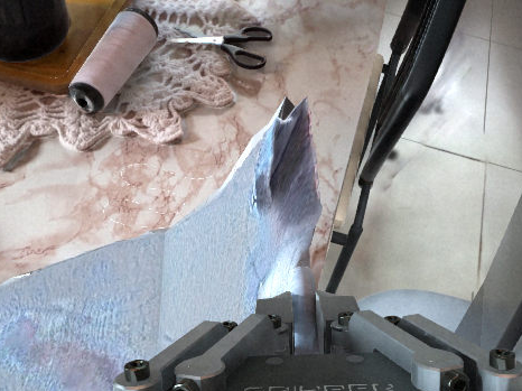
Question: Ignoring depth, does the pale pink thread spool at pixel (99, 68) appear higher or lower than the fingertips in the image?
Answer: higher

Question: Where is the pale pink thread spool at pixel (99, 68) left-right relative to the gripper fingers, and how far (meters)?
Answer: left: 0.198

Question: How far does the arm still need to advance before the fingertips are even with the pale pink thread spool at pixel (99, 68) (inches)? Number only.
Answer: 15.0

